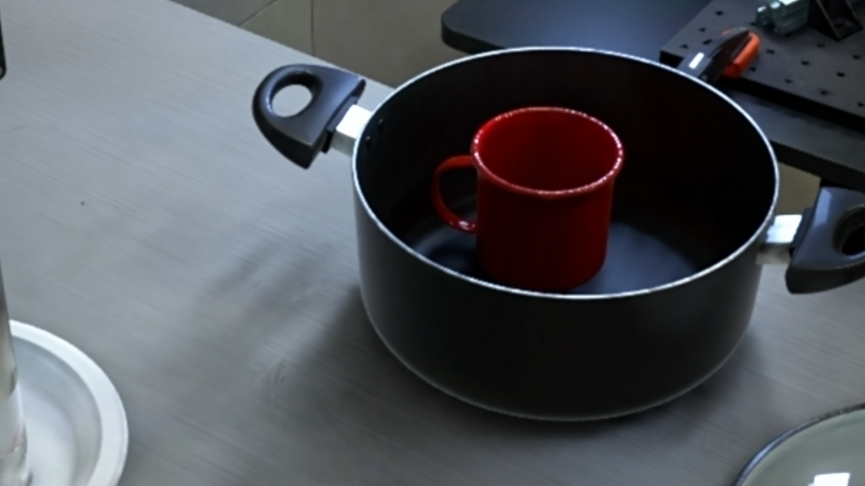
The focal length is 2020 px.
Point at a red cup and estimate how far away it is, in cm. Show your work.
Pixel: (549, 222)
Endpoints: (432, 179), (611, 212)
Size in the image = √((611 - 432)² + (212 - 179)²) = 182 px
Real size ≈ 11.2 cm
Distance = focal length · real size / size in the image = 2020 · 11.2 / 182 = 124.3 cm
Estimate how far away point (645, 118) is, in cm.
125.7
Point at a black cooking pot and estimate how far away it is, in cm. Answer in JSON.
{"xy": [714, 165], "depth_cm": 123.3}
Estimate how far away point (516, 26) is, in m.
1.391
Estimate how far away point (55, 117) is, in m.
1.367
